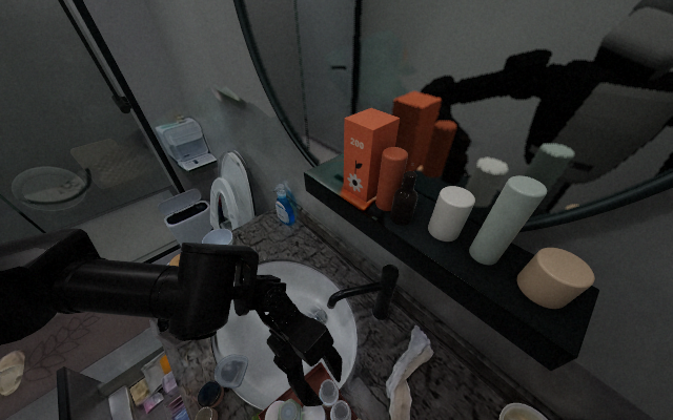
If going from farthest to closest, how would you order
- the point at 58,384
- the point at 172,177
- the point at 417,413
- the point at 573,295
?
1. the point at 172,177
2. the point at 58,384
3. the point at 417,413
4. the point at 573,295

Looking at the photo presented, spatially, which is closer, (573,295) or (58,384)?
(573,295)

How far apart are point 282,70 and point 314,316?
2.430 feet

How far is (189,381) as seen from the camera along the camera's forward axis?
0.578 m

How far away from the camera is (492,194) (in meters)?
0.344

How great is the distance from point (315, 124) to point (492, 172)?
15.08 inches

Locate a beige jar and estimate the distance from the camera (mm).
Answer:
(551, 285), 261 mm

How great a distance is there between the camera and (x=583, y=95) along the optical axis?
0.235 metres

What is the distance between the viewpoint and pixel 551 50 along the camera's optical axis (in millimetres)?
237

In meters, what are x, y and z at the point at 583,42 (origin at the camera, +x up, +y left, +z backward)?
(0.150, -0.221, -0.220)

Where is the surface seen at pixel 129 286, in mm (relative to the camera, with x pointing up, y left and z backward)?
(-103, 279, -333)

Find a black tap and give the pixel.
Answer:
(387,289)

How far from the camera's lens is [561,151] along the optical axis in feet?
0.877

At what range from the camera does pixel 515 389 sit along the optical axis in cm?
50.6

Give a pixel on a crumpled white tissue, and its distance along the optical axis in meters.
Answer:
(398, 391), 0.550 meters

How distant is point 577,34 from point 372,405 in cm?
68.6

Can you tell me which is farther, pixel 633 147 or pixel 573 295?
pixel 573 295

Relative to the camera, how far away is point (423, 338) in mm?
635

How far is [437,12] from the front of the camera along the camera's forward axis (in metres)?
0.291

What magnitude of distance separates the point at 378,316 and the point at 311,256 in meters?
0.290
